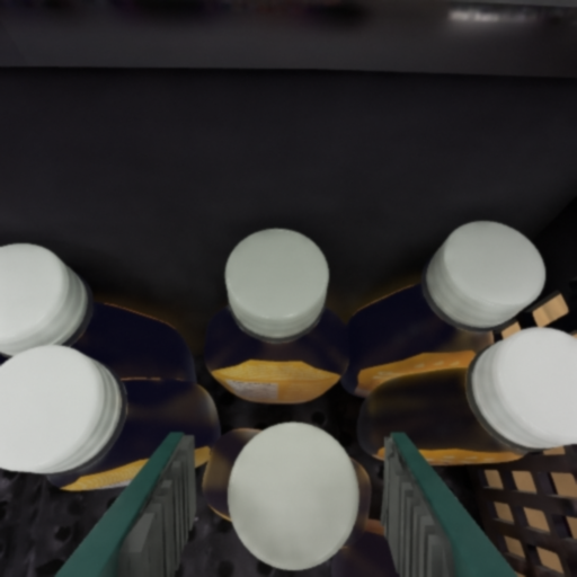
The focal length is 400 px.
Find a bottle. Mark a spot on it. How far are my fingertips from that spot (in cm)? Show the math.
Where the fingertips would meet: at (287, 473), depth ≈ 11.5 cm
Bottle: at (286, 286), depth ≈ 13.6 cm
Ahead = object depth − fingertip depth = 13.6 − 11.5 = 2.1 cm
Right of the fingertips ≈ 0.0 cm
Down from the fingertips ≈ -5.5 cm
Total distance = √(ahead² + right² + down²) = √(2.1² + 0.0² + (-5.5)²) = 5.9 cm
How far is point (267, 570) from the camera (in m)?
0.24
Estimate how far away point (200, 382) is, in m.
0.29
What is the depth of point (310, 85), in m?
0.10
